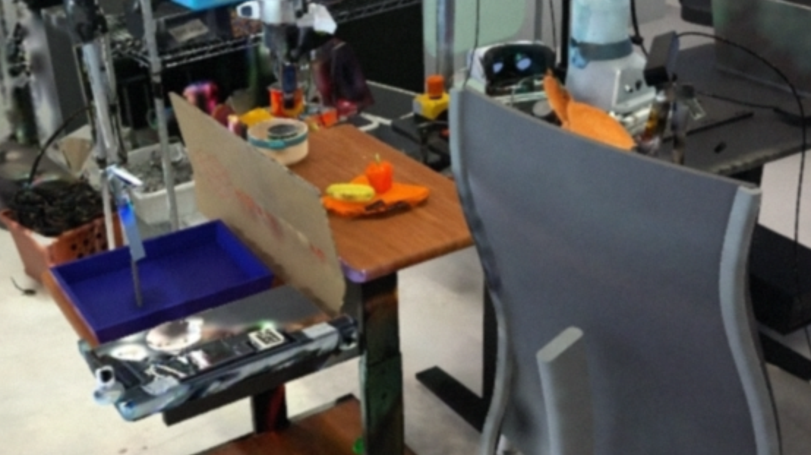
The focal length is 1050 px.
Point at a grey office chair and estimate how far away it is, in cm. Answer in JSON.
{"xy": [586, 413], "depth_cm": 138.9}
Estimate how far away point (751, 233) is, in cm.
108.7
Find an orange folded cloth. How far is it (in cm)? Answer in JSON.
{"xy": [401, 192], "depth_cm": 194.6}
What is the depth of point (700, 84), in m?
2.443
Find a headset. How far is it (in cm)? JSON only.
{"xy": [502, 56], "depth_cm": 234.0}
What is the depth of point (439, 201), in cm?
194.6
